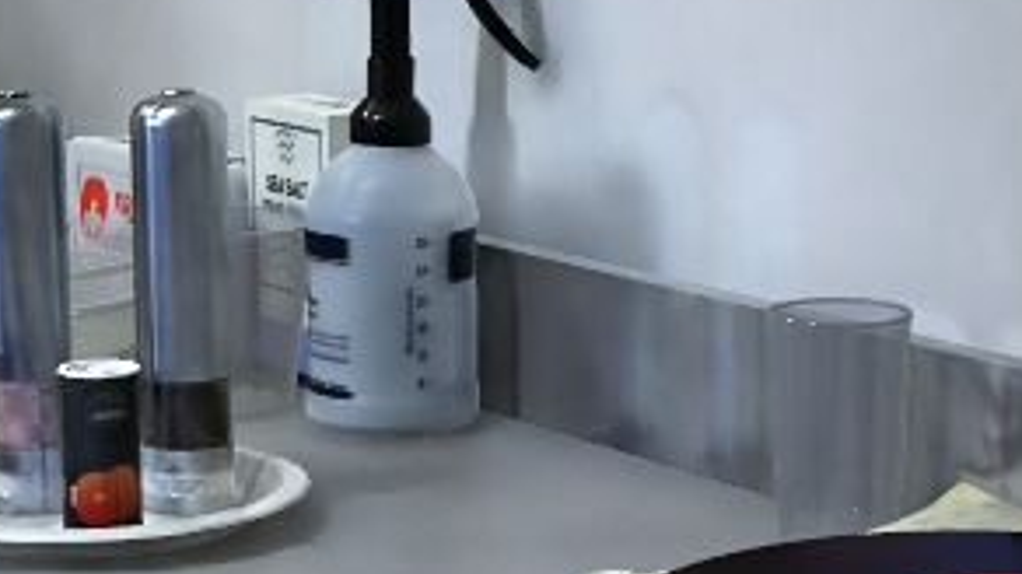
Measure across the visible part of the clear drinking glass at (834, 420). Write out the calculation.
True size ≈ 6.6 cm
Endpoints: (770, 420), (905, 420)
Size in the image = 905 - 770 = 135 px
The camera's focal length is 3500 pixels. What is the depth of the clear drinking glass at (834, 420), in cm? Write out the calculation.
Distance = focal length * true size / size in the image = 3500 * 6.6 / 135 = 171.1 cm
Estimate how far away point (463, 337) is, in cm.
201.0
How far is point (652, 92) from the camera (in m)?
1.929
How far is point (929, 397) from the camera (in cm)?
173.5
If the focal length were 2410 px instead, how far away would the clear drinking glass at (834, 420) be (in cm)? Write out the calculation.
Distance = focal length * true size / size in the image = 2410 * 6.6 / 135 = 117.8 cm
